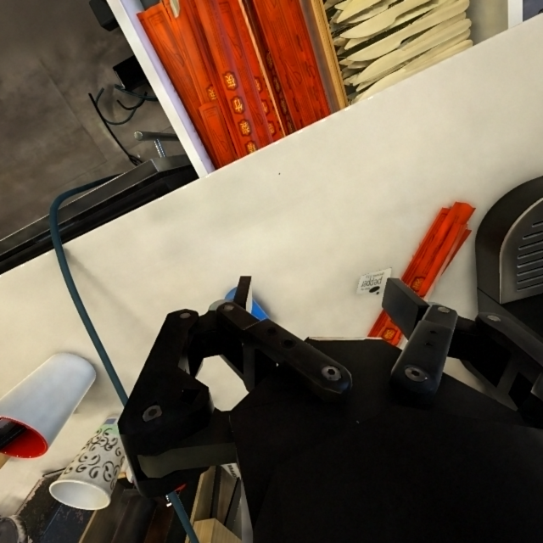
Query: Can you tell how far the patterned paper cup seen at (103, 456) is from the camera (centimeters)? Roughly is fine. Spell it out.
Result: forty centimetres
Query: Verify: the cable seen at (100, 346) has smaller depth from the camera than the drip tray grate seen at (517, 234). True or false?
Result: false
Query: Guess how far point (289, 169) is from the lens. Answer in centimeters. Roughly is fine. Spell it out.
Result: twenty-seven centimetres
